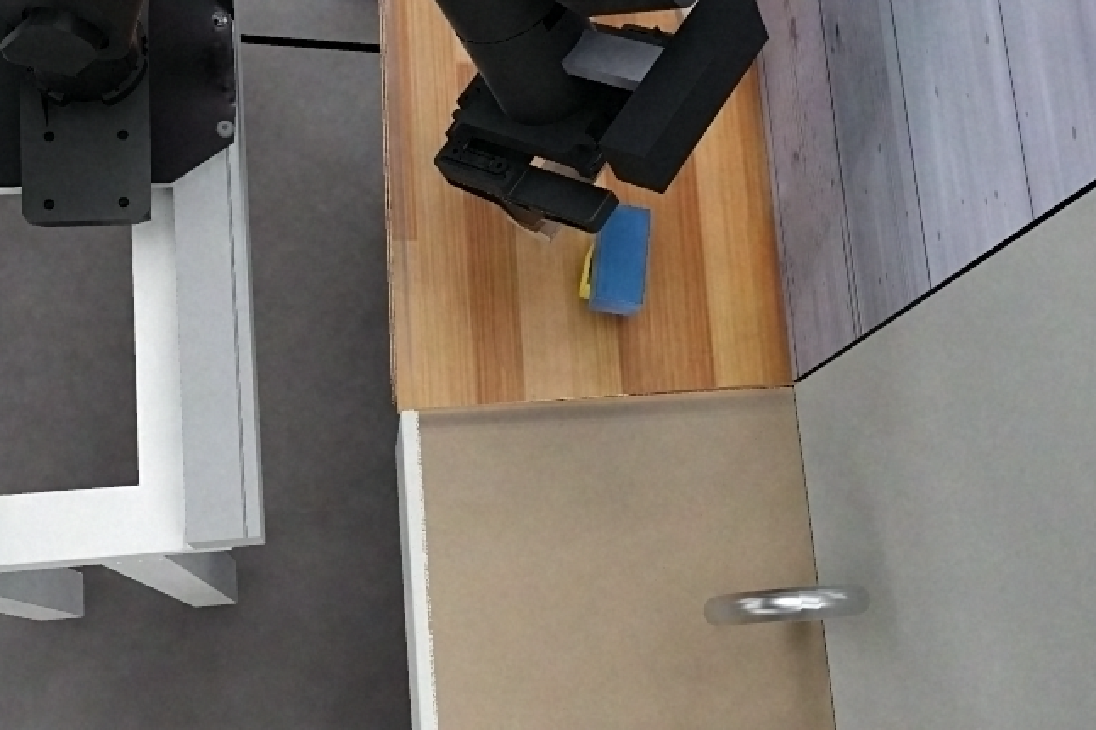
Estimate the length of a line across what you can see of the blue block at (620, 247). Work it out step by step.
True size ≈ 6.3 cm
Edges: (614, 313), (625, 205)
Size in pixels = √((625 - 614)² + (313 - 205)²) = 109 px
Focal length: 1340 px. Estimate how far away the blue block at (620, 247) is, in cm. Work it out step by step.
Depth = focal length · true size / size in pixels = 1340 · 6.3 / 109 = 77.4 cm
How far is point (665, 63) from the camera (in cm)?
57.2
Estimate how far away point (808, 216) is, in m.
0.779
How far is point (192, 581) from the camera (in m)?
0.982
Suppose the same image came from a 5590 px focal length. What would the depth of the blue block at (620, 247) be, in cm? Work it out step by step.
Depth = focal length · true size / size in pixels = 5590 · 6.3 / 109 = 323.1 cm
